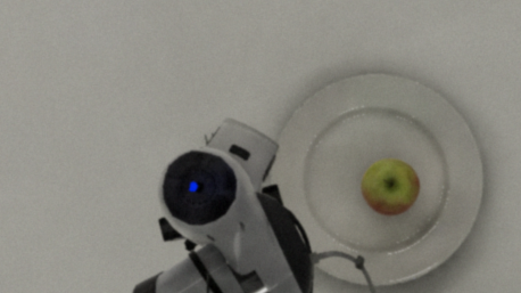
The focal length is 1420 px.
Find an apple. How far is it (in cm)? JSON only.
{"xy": [380, 181], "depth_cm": 165.5}
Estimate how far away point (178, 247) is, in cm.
174.0
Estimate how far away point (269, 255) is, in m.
1.304
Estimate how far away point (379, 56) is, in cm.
175.8
